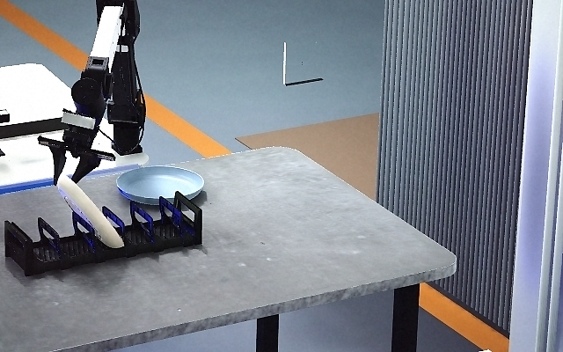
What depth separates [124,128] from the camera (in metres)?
4.996

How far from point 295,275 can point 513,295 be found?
1311mm

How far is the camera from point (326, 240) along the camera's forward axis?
15.040 feet

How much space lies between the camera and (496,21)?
5653mm

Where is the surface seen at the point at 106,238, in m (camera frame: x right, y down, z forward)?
(-0.355, 0.126, 4.404)

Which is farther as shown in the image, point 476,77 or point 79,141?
point 476,77

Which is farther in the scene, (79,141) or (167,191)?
(167,191)

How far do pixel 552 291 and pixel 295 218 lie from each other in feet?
3.187

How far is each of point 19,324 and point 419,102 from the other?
7.015 feet

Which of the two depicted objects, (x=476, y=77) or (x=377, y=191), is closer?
(x=476, y=77)

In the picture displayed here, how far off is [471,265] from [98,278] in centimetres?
181.3

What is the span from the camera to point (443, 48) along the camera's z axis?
19.354 feet

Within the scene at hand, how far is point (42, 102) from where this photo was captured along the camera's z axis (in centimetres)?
521.8

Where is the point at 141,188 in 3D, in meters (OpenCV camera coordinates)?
(-0.312, 0.028, 4.818)

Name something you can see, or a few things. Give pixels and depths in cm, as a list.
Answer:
- black plate rack (142, 236): 455.5 cm
- white plate (73, 194): 438.1 cm

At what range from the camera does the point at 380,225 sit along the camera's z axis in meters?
4.667

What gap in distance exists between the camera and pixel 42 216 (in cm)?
466.7

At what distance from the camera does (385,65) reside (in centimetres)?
618.6
